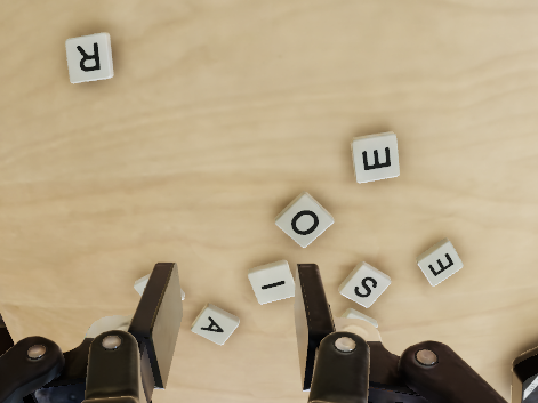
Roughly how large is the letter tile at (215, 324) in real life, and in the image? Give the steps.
True span ≈ 1.9 cm
Endpoints: (197, 315), (231, 332)
Apparent span = √((231 - 197)² + (332 - 315)²) = 38 px
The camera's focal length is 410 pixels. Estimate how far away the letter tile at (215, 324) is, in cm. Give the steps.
Distance from the camera = focal length · true span / apparent span = 410 · 1.9 / 38 = 20.5 cm
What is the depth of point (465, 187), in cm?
16.8
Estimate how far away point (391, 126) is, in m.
0.158
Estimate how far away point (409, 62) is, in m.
0.147
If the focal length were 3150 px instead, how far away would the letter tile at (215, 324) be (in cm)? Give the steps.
Distance from the camera = focal length · true span / apparent span = 3150 · 1.9 / 38 = 157.5 cm
